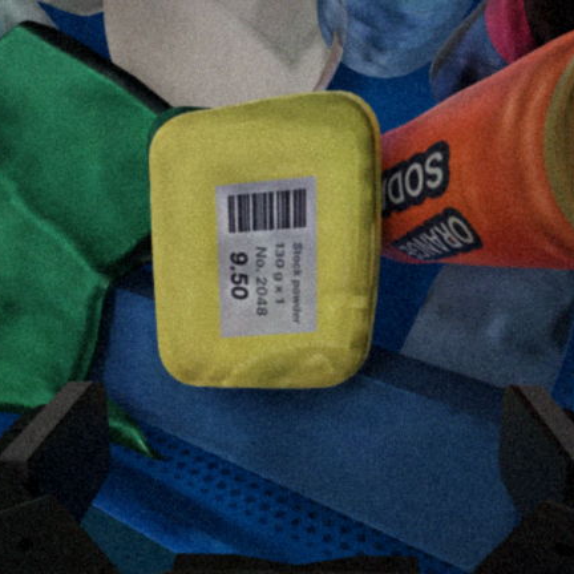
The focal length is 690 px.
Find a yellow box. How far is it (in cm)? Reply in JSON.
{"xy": [295, 247], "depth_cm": 21.6}
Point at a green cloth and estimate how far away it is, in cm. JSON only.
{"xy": [13, 300], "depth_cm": 29.2}
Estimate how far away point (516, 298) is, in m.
0.241
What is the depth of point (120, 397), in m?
0.288
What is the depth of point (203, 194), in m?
0.217
